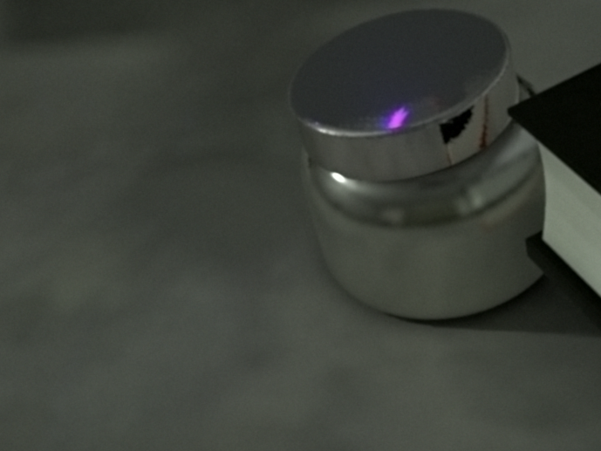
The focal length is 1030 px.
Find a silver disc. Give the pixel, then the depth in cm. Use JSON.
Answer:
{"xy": [390, 128], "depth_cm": 25.9}

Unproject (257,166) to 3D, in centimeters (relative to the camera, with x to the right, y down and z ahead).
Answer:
(-1.5, -2.1, 36.2)

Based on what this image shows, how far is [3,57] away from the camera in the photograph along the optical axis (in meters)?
0.457

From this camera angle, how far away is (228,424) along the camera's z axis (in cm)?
28.5

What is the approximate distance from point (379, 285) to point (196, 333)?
60 millimetres

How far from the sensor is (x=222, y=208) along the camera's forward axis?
0.350 meters

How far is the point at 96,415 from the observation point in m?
0.298

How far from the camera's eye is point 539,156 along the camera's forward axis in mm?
272

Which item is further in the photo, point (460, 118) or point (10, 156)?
point (10, 156)

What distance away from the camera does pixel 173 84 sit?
0.411 meters

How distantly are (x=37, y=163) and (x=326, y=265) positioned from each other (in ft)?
0.442

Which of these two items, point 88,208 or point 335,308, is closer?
point 335,308

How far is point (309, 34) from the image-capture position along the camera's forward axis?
415mm

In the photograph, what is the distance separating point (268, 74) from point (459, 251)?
0.156 m

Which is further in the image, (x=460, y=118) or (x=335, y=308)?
(x=335, y=308)

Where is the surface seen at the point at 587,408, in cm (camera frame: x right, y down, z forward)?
(7.3, 4.6, 26.2)

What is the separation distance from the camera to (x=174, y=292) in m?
0.326

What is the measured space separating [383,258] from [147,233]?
0.337ft
